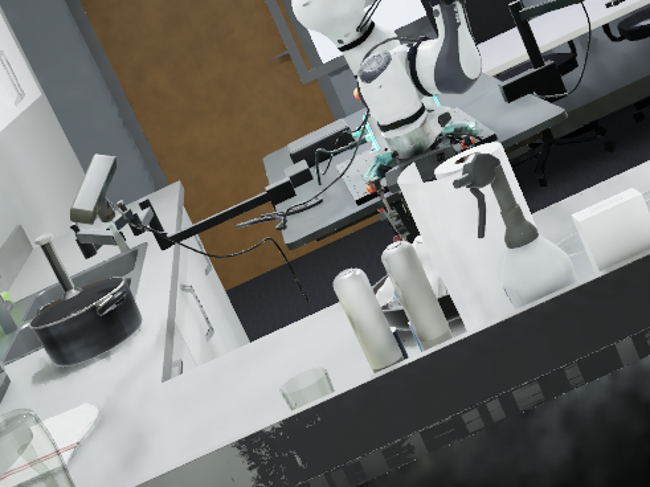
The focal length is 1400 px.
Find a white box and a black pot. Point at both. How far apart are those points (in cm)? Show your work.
White box: at (614, 229), depth ≈ 191.6 cm
Black pot: at (89, 332), depth ≈ 316.4 cm
Difference across the image ≈ 89.9 cm
Depth difference = 316.4 − 191.6 = 124.8 cm
Distance = √(difference across the image² + depth difference²) = √(89.9² + 124.8²) = 153.8 cm
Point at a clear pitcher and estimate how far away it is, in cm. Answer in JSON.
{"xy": [45, 483], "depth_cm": 205.8}
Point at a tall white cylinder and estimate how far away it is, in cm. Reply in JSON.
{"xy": [372, 342], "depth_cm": 200.1}
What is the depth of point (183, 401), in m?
2.58
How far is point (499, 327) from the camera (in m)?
1.92
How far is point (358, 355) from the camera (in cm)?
237.4
